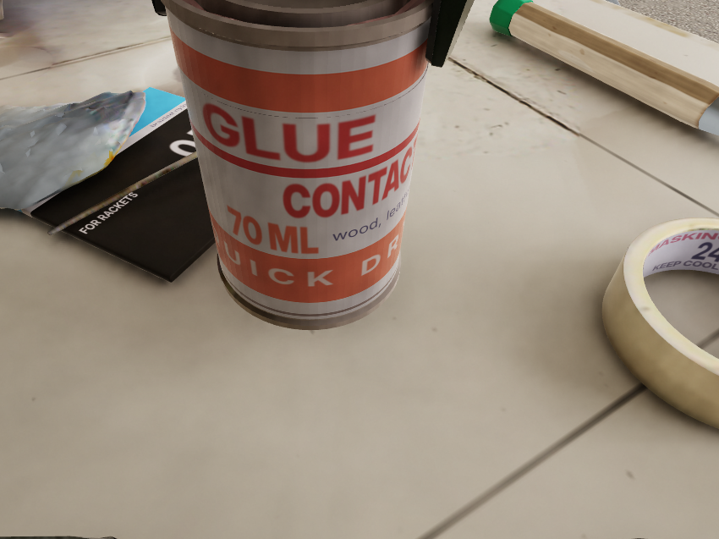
Operator: Tell me how far it is between the orange white can located at (348, 195) and the cream masking tape roll located at (655, 338).
Robot: 12.7 cm
Operator: If I'm looking through this camera, how far away is the orange white can located at (348, 195)?
Robot: 14.6 cm
Operator: What depth would a depth sensor at the camera report for the cream masking tape roll located at (655, 338)?
Robot: 19.5 cm
Operator: How far does the camera sit from the point at (306, 336)?
Robot: 22.2 cm
Operator: As seen in the photo, which lies farther from the camera: the point at (360, 110) or the point at (384, 341)?
Robot: the point at (384, 341)
Operator: the point at (285, 316) further from lens than the point at (665, 2)
Robot: no
